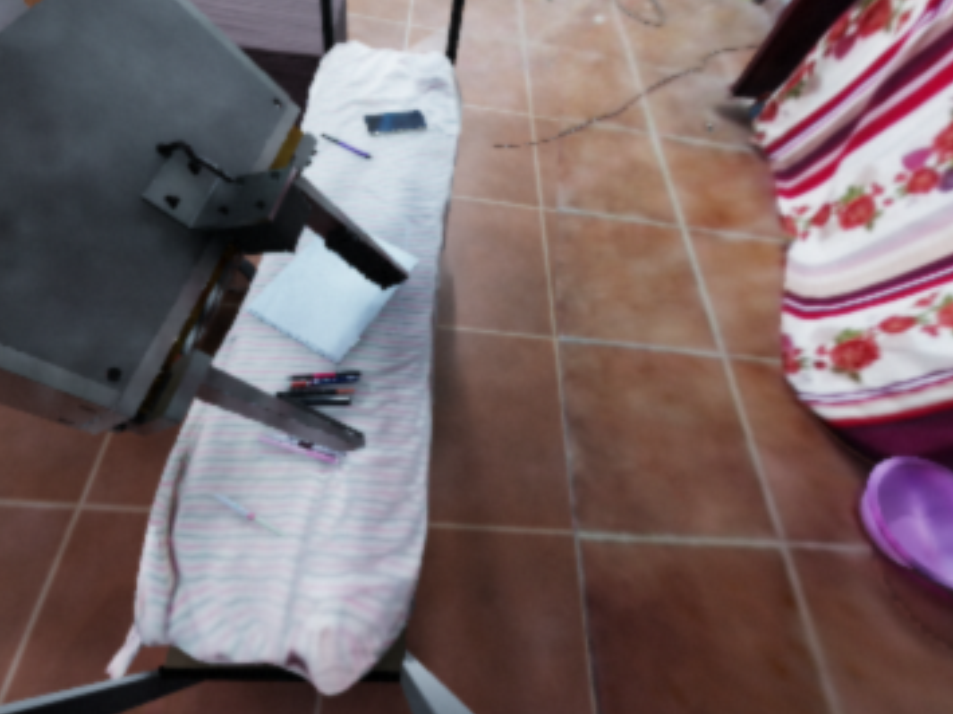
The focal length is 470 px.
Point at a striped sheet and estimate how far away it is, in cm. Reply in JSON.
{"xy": [336, 613], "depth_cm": 64.1}
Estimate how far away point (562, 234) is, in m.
1.79
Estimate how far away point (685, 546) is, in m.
1.26
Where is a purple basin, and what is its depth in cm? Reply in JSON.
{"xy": [935, 508], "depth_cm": 138.6}
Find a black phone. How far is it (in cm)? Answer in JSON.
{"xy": [377, 122], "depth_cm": 121.3}
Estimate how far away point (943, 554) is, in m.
1.33
